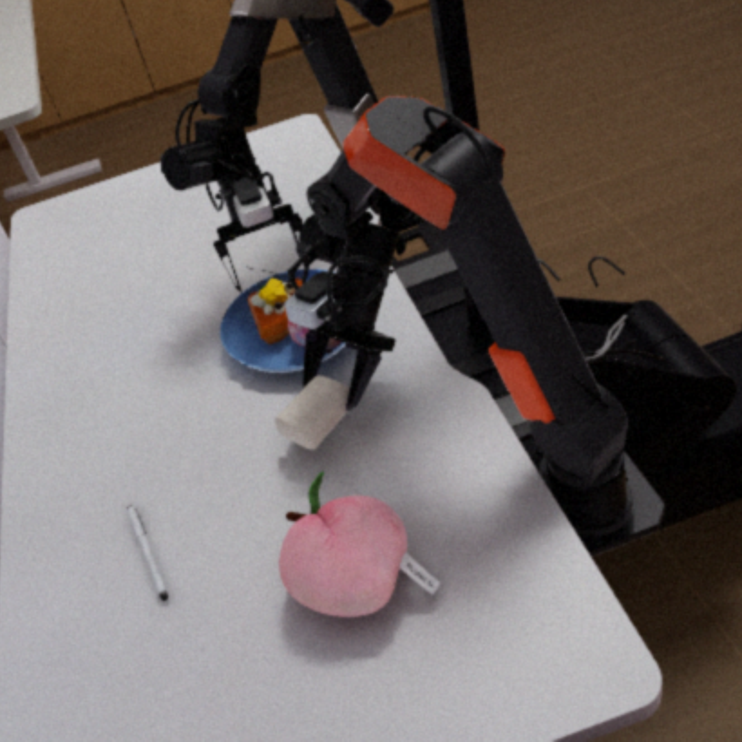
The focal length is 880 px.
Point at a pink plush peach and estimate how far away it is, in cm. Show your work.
Pixel: (332, 569)
Opposite edges: (329, 615), (387, 503)
Apparent span = sqrt((387 - 329)^2 + (615 - 503)^2) = 126 px
True span: about 11.9 cm
Distance from the camera = focal length * true span / apparent span = 880 * 11.9 / 126 = 83.1 cm
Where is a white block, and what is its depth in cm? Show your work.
Pixel: (303, 411)
Opposite edges: (290, 439), (338, 381)
Apparent span = sqrt((338 - 290)^2 + (439 - 381)^2) = 75 px
True span: about 8.7 cm
Distance from the camera = focal length * true span / apparent span = 880 * 8.7 / 75 = 102.1 cm
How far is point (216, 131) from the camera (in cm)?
112.9
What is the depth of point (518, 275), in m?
0.82
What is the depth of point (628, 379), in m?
1.27
